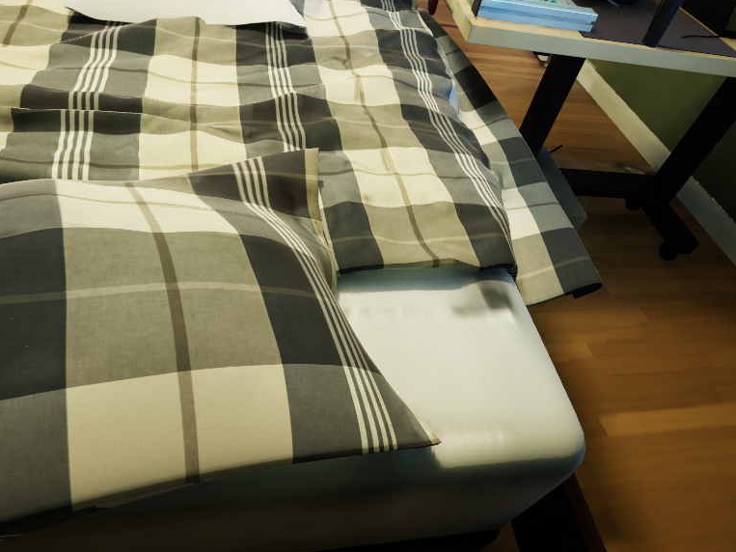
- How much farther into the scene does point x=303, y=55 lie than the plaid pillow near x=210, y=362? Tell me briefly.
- by 64.6cm
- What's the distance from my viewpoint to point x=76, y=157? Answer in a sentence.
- Its depth is about 64.4cm.
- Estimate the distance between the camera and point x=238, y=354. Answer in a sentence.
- It's 37.2cm away.
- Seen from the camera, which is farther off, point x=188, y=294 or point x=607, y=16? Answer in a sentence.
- The more distant is point x=607, y=16.
